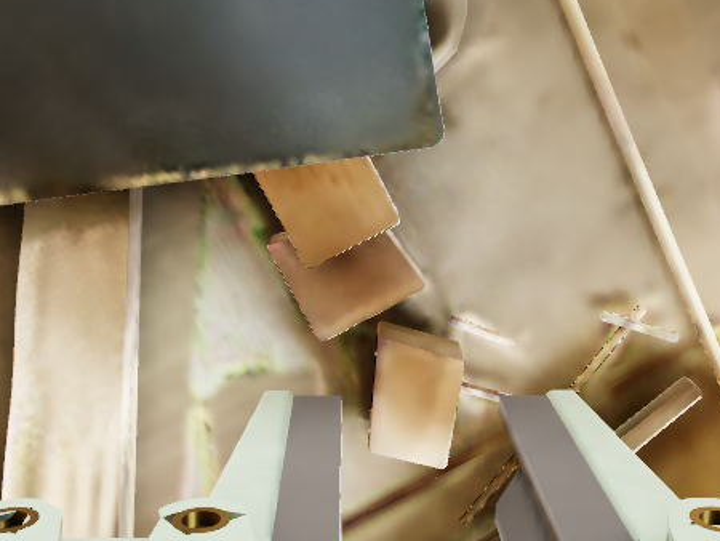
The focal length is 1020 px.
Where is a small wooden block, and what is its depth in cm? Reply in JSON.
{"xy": [413, 407], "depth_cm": 16.7}
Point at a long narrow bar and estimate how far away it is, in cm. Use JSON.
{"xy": [644, 426], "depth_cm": 17.3}
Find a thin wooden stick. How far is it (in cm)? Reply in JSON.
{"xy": [599, 76], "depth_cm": 16.8}
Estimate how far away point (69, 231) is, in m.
0.17
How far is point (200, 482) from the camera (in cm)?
18.3
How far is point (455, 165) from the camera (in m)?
0.17
